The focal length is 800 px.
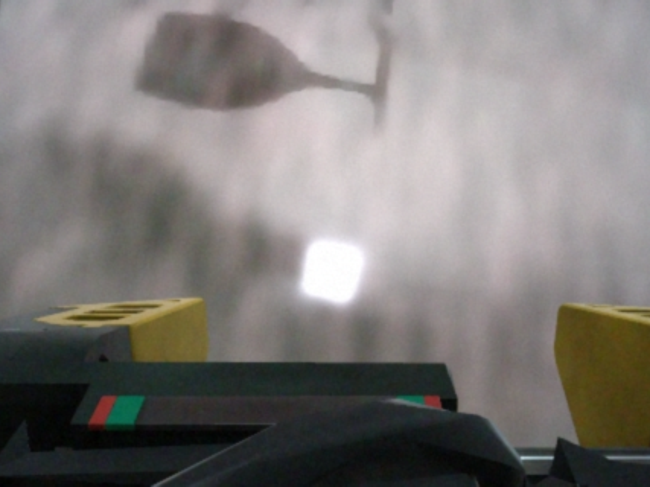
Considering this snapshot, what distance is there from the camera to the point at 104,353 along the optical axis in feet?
0.391

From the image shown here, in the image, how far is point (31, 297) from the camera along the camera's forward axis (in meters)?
0.554

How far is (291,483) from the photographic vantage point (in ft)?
0.124

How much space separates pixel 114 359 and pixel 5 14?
0.604 meters

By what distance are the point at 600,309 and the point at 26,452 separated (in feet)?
0.385

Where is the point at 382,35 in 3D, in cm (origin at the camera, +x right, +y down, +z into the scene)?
(4.8, -17.1, 65.4)

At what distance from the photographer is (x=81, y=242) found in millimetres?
571

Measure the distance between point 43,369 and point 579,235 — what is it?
1.749 ft

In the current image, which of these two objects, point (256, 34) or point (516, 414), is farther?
point (256, 34)

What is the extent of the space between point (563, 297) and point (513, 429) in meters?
0.105

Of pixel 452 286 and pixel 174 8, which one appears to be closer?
pixel 452 286

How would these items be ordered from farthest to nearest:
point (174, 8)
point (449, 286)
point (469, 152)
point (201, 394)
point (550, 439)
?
point (174, 8) > point (469, 152) > point (449, 286) > point (550, 439) > point (201, 394)

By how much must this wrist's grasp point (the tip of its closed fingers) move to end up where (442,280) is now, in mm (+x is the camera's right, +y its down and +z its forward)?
(70, 8, 375)

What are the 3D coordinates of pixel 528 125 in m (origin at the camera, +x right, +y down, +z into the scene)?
(0.161, -0.093, 0.626)

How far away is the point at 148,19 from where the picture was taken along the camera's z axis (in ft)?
2.135

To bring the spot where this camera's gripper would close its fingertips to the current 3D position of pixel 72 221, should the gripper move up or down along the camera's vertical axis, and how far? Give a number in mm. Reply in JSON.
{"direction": "up", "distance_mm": 35}

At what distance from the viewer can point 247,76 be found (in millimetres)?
633

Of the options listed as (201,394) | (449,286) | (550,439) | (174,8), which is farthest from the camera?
(174,8)

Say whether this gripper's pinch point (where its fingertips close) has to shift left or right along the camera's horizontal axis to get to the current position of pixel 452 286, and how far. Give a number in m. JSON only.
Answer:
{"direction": "right", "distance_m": 0.078}

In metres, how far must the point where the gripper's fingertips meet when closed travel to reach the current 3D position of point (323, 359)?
0.354

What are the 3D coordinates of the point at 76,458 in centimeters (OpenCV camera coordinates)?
(-2.9, 2.5, 9.4)

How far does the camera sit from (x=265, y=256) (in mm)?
573

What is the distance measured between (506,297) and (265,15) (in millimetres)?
302

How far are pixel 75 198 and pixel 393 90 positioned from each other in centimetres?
25.7

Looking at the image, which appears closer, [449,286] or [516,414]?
[516,414]

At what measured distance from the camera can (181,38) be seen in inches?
25.38

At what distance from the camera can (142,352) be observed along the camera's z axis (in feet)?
0.452
